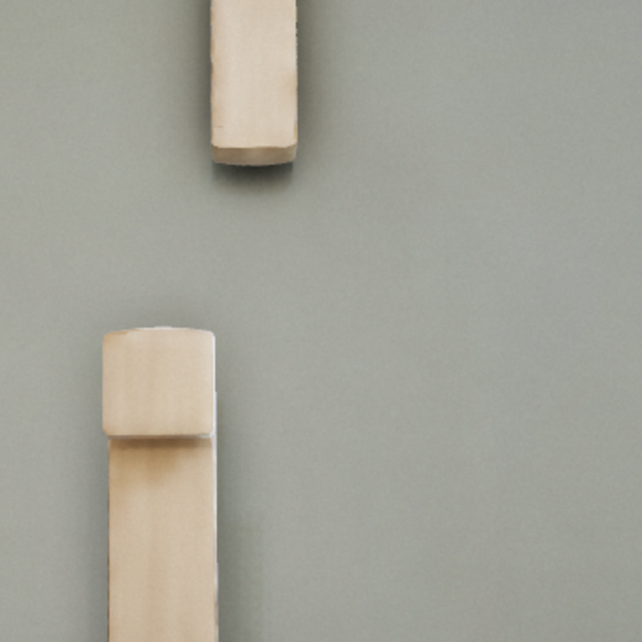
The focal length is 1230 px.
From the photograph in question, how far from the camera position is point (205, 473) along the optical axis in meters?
0.126

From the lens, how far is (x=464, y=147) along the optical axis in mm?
173

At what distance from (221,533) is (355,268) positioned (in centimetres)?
4.1

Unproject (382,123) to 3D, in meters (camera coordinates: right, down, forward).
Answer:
(0.008, -0.027, 0.173)

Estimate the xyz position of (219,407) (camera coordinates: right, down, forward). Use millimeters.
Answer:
(-14, 12, 165)

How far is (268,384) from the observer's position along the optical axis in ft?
0.545

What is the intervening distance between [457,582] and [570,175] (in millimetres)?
58

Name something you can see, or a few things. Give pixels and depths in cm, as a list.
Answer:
- light wooden bar [266, 76]: 16.1 cm

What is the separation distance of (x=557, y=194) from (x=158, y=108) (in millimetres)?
57

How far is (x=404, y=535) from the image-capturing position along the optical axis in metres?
0.164

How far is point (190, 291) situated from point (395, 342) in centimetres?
2.9

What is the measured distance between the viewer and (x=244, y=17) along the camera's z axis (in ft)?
0.532

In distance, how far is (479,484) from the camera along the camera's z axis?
16.6 cm

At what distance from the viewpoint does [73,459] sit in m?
0.163

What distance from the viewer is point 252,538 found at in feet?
0.534
